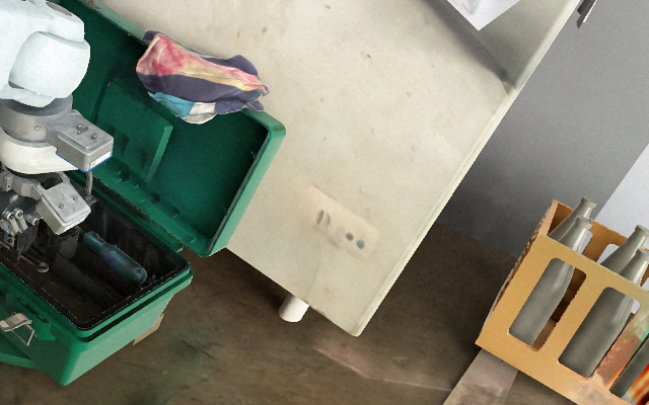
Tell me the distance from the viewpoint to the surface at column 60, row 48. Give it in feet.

Its depth is about 2.2 feet.

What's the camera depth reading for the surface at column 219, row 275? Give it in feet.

4.5 feet.

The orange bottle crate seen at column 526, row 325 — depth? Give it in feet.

The camera is 4.5 feet from the orange bottle crate seen at column 526, row 325.

